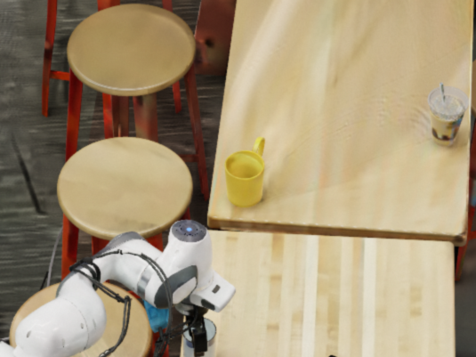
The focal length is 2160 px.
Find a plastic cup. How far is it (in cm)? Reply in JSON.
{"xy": [447, 126], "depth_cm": 502.7}
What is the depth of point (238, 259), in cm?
483.9
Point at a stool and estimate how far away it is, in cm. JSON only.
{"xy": [152, 53], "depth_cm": 569.8}
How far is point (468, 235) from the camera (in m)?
5.946
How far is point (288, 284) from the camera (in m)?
4.796
